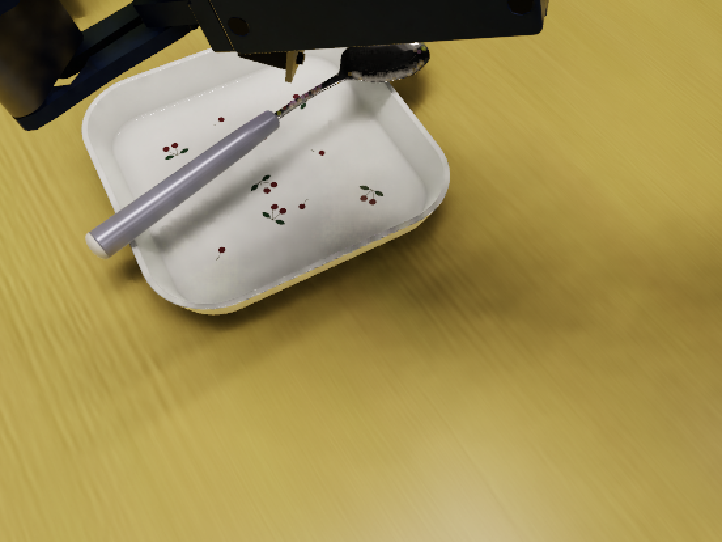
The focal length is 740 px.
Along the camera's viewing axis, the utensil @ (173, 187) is 33 cm out.
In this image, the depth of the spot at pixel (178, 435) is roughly 31 cm.
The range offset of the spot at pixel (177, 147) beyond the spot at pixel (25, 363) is 6 cm.
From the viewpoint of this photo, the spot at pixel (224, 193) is 37 cm away.
